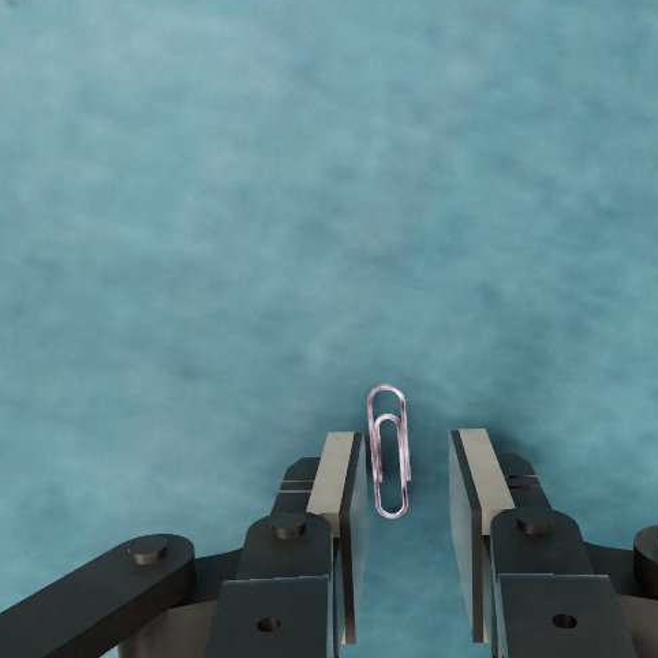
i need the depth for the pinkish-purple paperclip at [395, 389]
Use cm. 16.0 cm
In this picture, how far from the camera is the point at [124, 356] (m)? 0.165 m
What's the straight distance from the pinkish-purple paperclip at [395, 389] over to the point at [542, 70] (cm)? 6.6 cm
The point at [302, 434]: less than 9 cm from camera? No
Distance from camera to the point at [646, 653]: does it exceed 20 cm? No
